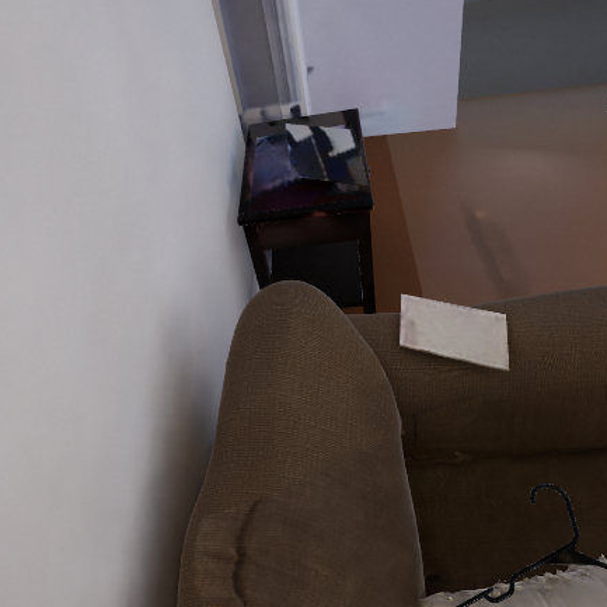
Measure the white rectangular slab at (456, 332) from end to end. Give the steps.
Actual size ~ 19.5 cm
Endpoints: (401, 322), (507, 343)
Size in the image = sqrt((507 - 401)**2 + (343 - 322)**2) = 108 px
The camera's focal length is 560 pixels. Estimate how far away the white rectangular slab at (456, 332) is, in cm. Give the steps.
Depth = focal length * actual size / size in the image = 560 * 19.5 / 108 = 101.1 cm
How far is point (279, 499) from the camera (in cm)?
81.5
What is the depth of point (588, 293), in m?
1.101
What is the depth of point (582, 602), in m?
0.842
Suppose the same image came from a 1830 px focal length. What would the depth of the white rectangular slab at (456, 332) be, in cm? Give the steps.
Depth = focal length * actual size / size in the image = 1830 * 19.5 / 108 = 330.4 cm
